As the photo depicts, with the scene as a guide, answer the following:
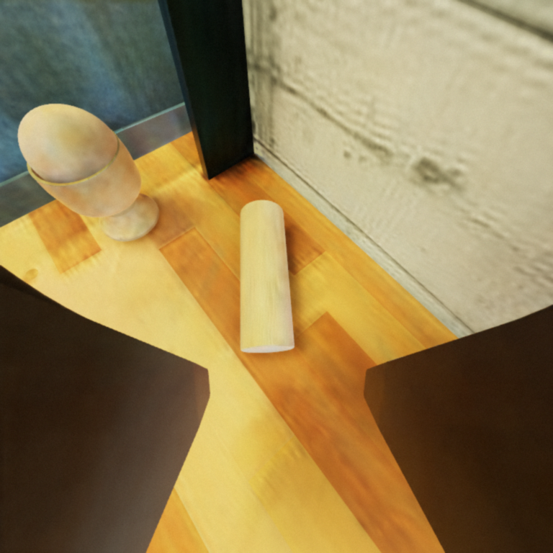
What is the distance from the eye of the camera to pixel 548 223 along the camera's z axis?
3.28 inches

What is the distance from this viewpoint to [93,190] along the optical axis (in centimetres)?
12.8

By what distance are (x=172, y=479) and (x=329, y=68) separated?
0.160 m

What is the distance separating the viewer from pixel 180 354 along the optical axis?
0.477ft

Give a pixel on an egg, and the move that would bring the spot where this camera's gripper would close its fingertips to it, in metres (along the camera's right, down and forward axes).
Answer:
(86, 150), offset (-0.095, -0.098, 0.028)

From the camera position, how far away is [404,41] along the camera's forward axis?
3.33 inches

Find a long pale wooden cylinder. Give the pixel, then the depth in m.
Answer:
[258,235], 0.144 m

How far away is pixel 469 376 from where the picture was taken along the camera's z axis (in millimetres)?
43

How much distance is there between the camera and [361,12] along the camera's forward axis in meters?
0.089

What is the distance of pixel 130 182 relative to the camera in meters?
0.143

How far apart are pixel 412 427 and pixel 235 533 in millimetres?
111

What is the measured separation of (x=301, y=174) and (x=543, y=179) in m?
0.126

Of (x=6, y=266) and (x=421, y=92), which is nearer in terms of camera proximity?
(x=421, y=92)

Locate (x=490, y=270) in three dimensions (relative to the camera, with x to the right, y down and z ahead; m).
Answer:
(0.094, -0.003, 0.109)

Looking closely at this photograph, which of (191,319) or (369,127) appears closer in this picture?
(369,127)

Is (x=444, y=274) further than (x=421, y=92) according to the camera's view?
Yes

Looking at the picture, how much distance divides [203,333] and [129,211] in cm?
9.6

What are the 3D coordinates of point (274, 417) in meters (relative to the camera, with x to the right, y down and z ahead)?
(-0.001, 0.076, 0.133)

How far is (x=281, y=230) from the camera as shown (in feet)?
0.499
